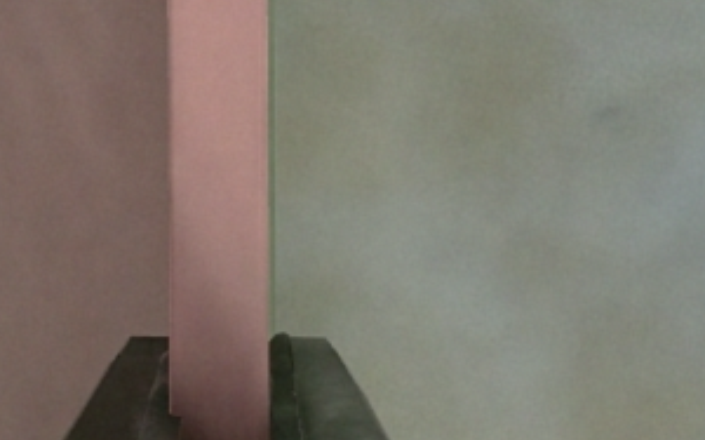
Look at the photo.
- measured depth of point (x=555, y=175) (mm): 256
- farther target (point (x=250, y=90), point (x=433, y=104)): point (x=433, y=104)
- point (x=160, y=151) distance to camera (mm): 201
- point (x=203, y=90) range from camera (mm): 117
